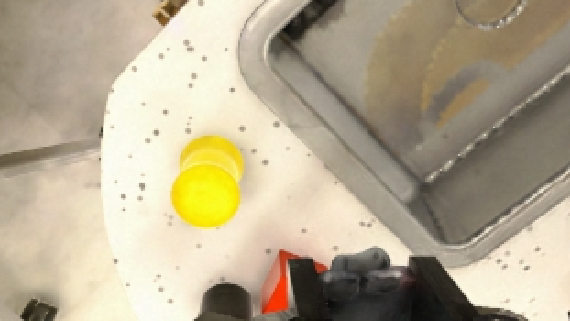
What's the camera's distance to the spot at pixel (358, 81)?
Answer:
Approximately 36.7 centimetres.
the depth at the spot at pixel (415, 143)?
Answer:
Approximately 38.4 centimetres.
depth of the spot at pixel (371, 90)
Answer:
Approximately 37.0 centimetres.
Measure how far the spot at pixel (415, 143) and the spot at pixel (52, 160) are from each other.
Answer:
Approximately 55.0 centimetres.
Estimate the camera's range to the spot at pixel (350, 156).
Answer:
Approximately 30.9 centimetres.
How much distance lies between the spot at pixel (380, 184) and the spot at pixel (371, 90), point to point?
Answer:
Approximately 7.7 centimetres.
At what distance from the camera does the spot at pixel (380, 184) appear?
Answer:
Approximately 31.6 centimetres.
